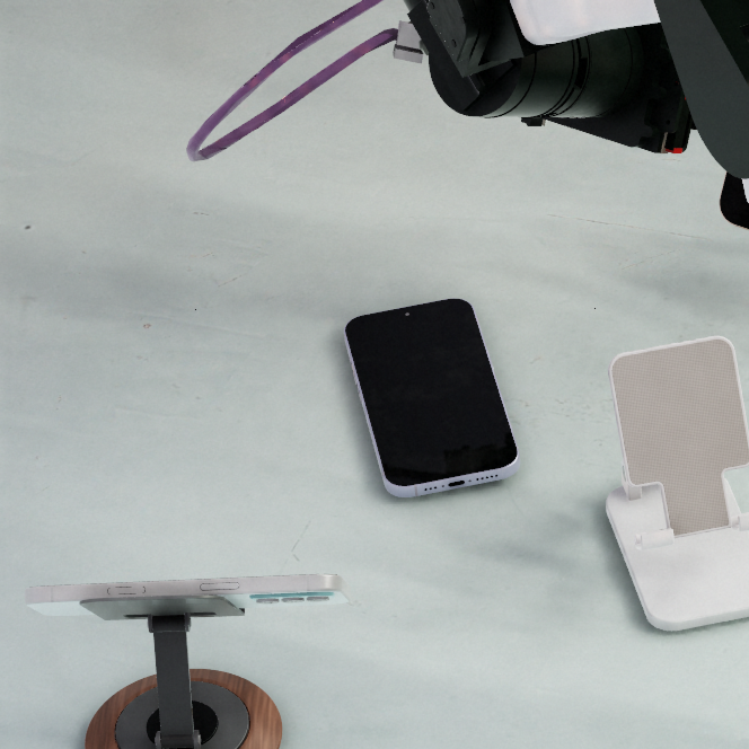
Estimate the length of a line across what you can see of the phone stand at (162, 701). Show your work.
Real size ≈ 8.1 cm
Edge pixels: (102, 704), (270, 698)
Size in pixels = √((270 - 102)² + (704 - 698)²) = 168 px
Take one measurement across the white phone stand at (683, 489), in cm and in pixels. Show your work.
Real size ≈ 13.9 cm
Edge pixels: (655, 346), (710, 623)
Size in pixels = √((710 - 655)² + (623 - 346)²) = 282 px
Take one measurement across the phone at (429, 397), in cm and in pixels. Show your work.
Real size ≈ 7.2 cm
Edge pixels: (365, 416), (496, 379)
Size in pixels = √((496 - 365)² + (416 - 379)²) = 136 px
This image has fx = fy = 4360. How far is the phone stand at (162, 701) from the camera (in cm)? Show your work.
Depth = focal length · real size / size in pixels = 4360 · 8.1 / 168 = 210.2 cm
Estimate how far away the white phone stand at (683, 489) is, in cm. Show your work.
Depth = focal length · real size / size in pixels = 4360 · 13.9 / 282 = 214.9 cm
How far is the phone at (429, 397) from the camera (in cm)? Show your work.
Depth = focal length · real size / size in pixels = 4360 · 7.2 / 136 = 230.8 cm
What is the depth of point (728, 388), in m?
2.145
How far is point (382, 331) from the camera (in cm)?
232.5
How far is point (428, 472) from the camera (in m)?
2.235
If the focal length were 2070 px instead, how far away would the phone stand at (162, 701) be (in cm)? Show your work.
Depth = focal length · real size / size in pixels = 2070 · 8.1 / 168 = 99.8 cm
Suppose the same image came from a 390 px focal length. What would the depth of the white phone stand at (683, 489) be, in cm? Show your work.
Depth = focal length · real size / size in pixels = 390 · 13.9 / 282 = 19.2 cm
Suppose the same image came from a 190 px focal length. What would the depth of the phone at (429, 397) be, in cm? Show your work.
Depth = focal length · real size / size in pixels = 190 · 7.2 / 136 = 10.1 cm
